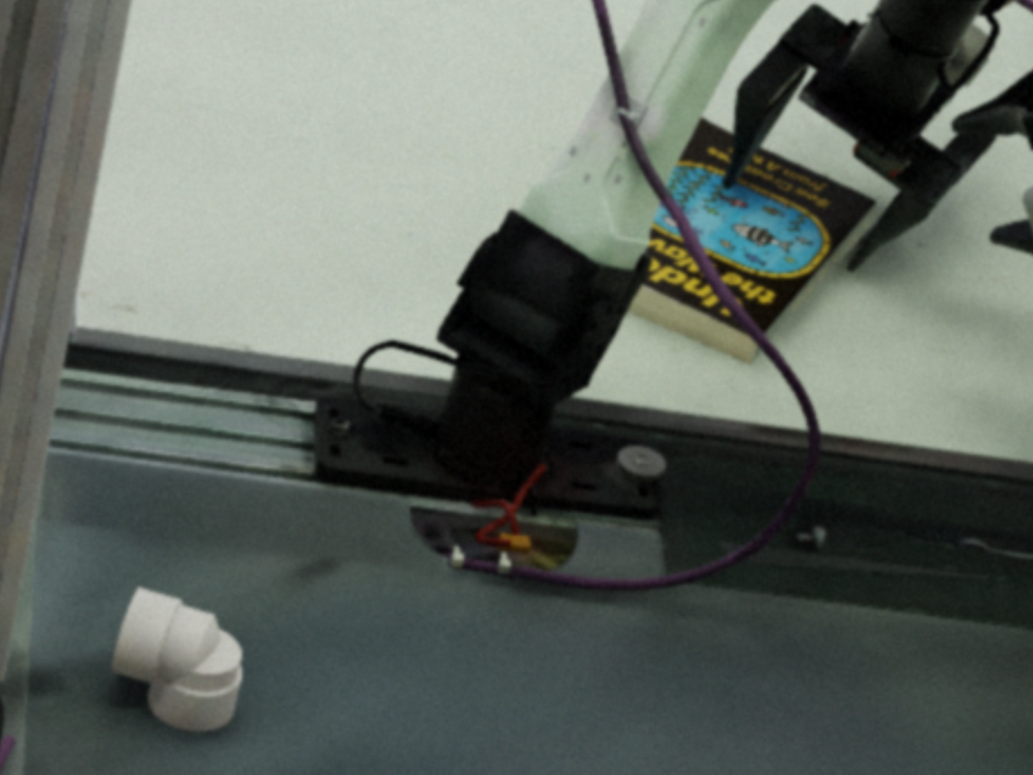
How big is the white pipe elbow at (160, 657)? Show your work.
Physical size ≈ 7.0 cm
Opposite edges: (117, 643), (239, 683)
Size in the image = √((239 − 117)² + (683 − 643)²) = 128 px
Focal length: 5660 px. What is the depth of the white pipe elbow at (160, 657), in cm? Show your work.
Depth = focal length × physical size / size in the image = 5660 × 7.0 / 128 = 309.5 cm
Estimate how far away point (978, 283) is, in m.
3.56
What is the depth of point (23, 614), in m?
3.03
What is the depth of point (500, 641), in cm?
311.9
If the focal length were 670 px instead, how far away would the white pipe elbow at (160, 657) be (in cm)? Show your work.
Depth = focal length × physical size / size in the image = 670 × 7.0 / 128 = 36.6 cm
